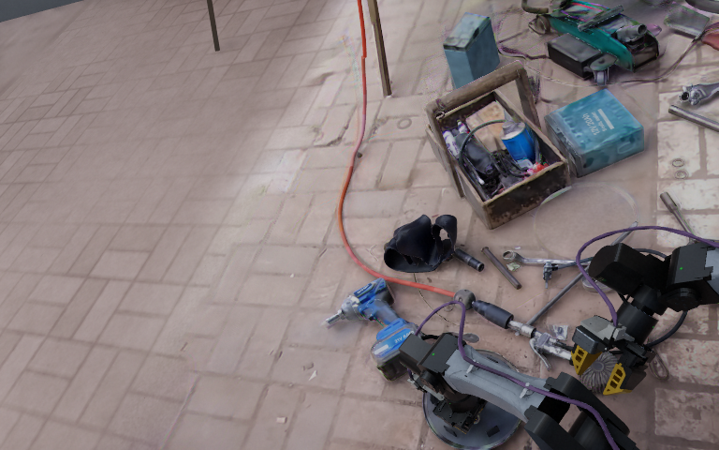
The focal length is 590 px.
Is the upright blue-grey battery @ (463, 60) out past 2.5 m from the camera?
No.
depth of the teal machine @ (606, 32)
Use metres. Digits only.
1.55
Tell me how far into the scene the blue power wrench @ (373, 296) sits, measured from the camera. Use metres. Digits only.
1.34
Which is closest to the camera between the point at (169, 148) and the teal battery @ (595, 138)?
teal battery @ (595, 138)
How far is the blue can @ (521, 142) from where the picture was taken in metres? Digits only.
1.41
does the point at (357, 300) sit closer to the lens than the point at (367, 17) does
Yes.
